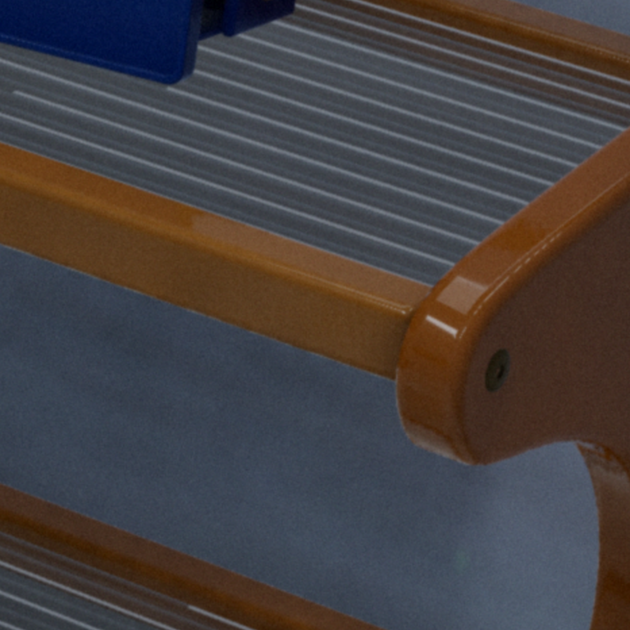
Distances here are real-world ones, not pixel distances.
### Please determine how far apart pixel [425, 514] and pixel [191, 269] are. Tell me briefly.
Roughly 8.2 inches.

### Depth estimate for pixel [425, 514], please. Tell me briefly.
It's roughly 38.4 inches from the lens.

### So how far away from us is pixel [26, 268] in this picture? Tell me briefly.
Somewhere near 40.6 inches.

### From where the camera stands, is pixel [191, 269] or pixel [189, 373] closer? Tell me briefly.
Looks like pixel [191, 269].

